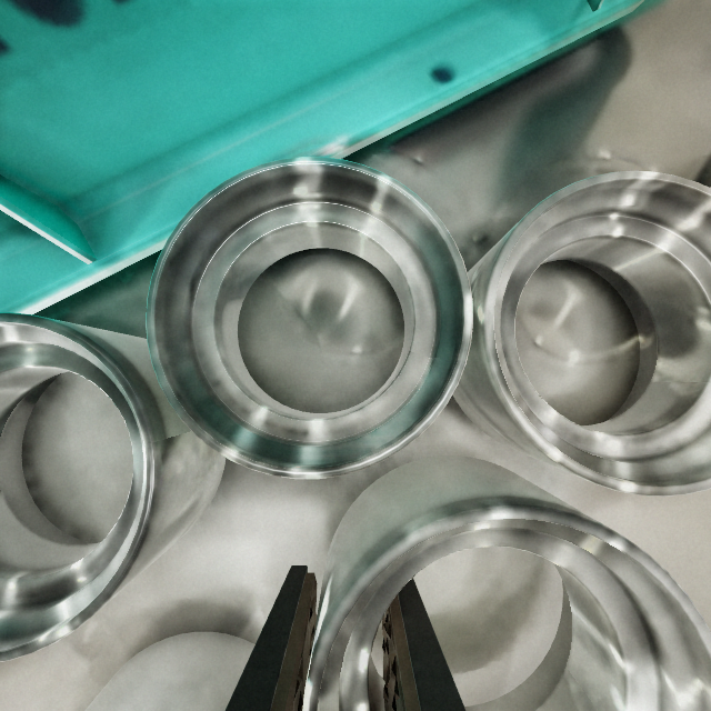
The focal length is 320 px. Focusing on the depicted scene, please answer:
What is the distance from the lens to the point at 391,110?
96 millimetres

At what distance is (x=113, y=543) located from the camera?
0.249 feet

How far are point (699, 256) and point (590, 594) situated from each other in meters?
0.086

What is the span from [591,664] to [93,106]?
16.2 cm

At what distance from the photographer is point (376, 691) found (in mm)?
70

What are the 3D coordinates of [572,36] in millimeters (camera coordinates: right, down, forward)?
(71, -105, 104)

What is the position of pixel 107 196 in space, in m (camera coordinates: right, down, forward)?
(-0.068, -0.044, 0.088)

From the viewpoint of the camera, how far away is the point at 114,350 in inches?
2.92

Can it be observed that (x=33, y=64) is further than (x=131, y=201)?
No

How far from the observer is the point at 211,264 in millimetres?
82

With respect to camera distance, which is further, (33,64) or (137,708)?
(137,708)

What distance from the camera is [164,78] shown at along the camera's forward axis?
6.9 centimetres

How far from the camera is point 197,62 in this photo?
2.73 inches

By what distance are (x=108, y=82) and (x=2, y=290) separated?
6.4cm

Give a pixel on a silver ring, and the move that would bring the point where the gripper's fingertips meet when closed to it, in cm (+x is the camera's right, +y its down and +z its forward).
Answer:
(237, 251), offset (-2.9, -9.2, 0.5)

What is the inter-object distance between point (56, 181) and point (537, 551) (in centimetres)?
13.8

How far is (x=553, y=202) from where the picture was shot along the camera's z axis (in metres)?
0.073
